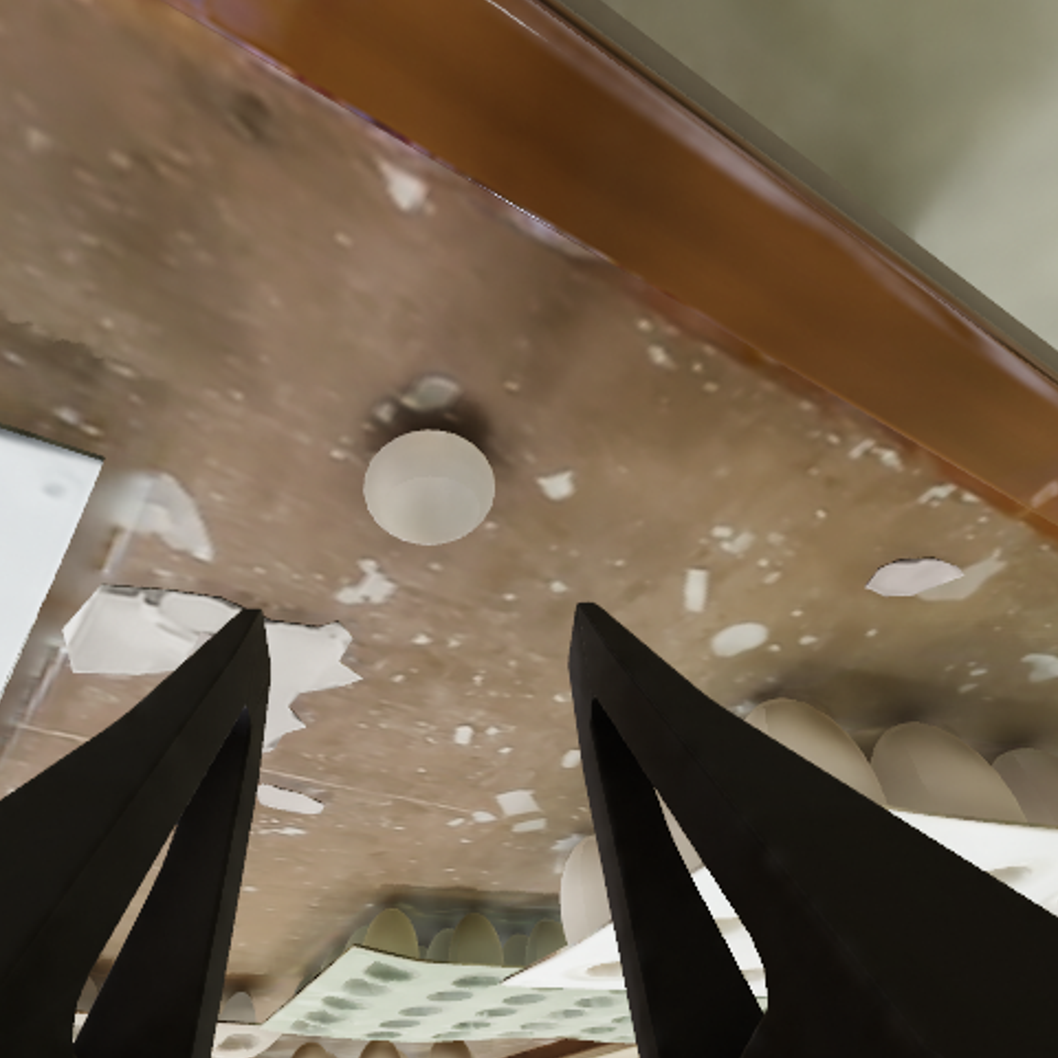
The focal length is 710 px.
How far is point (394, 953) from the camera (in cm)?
30.7
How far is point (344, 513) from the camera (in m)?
0.153
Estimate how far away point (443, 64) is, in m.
0.094
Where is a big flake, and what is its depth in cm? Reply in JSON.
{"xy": [122, 632], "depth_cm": 17.4}
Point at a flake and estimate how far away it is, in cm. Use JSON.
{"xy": [920, 577], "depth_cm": 17.7}
